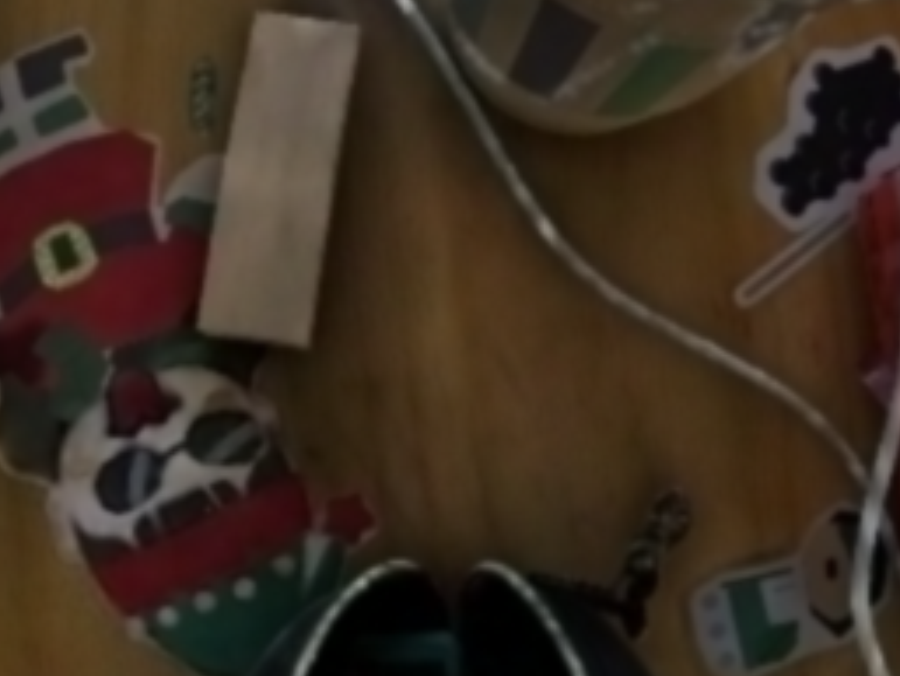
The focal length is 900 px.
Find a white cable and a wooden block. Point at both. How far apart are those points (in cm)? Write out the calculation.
White cable: pixel (873, 513), depth ≈ 13.4 cm
Wooden block: pixel (288, 218), depth ≈ 19.2 cm
Difference across the image ≈ 11.9 cm
Depth difference = 19.2 - 13.4 = 5.8 cm
Straight-line distance = √(difference across the image² + depth difference²) = √(11.9² + 5.8²) = 13.2 cm
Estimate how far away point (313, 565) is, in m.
0.201
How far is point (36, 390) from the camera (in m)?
0.193
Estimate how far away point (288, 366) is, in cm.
20.4
